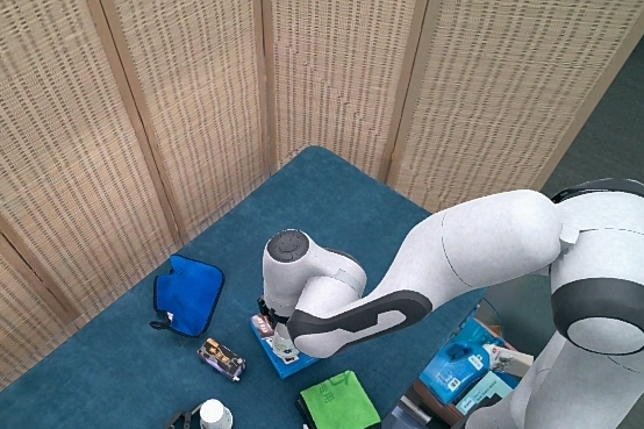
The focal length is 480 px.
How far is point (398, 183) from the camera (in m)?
1.95
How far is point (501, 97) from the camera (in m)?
1.51
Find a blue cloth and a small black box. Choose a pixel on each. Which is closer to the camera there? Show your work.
Blue cloth: at (190, 286), depth: about 124.8 cm
Small black box: at (228, 365), depth: about 111.9 cm
Comparison: 111.9 < 124.8
Answer: small black box
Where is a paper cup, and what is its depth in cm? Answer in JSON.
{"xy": [221, 422], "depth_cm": 100.8}
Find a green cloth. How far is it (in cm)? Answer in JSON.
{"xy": [327, 406], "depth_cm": 106.9}
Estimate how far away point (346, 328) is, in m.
0.69
